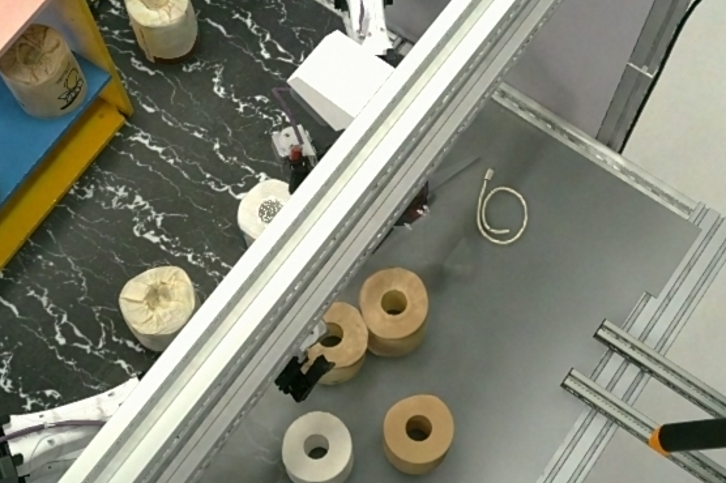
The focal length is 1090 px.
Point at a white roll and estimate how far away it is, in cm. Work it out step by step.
Position in the image: (295, 461)
Edges: (282, 451), (352, 451)
Span in the image = 352 - 282 = 70 px
Physical span ≈ 10.2 cm
Depth = focal length × physical span / span in the image = 1090 × 10.2 / 70 = 158.8 cm
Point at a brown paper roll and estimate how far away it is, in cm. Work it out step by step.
Position in the image: (54, 95)
Edges: (12, 93), (73, 53)
Span in the image = √((73 - 12)² + (93 - 53)²) = 73 px
Physical span ≈ 11.0 cm
Depth = focal length × physical span / span in the image = 1090 × 11.0 / 73 = 164.2 cm
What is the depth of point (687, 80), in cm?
281.7
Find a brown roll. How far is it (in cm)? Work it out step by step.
Position in the image: (439, 439)
Edges: (384, 434), (454, 434)
Span in the image = 454 - 384 = 70 px
Physical span ≈ 10.4 cm
Depth = focal length × physical span / span in the image = 1090 × 10.4 / 70 = 161.9 cm
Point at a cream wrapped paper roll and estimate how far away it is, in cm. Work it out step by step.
Position in the image: (163, 29)
Edges: (133, 28), (192, 8)
Span in the image = √((192 - 133)² + (28 - 8)²) = 62 px
Physical span ≈ 10.7 cm
Depth = focal length × physical span / span in the image = 1090 × 10.7 / 62 = 188.1 cm
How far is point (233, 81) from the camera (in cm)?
191.7
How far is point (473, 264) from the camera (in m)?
1.816
